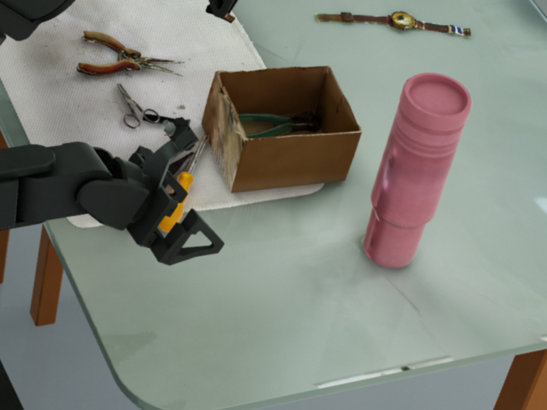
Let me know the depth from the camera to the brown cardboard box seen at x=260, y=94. ~2.54 m
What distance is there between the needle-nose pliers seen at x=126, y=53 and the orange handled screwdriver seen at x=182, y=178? ~0.25 m
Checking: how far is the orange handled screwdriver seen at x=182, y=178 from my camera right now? ~2.44 m
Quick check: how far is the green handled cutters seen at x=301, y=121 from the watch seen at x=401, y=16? ~0.32 m
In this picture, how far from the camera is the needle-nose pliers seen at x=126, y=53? ~2.61 m
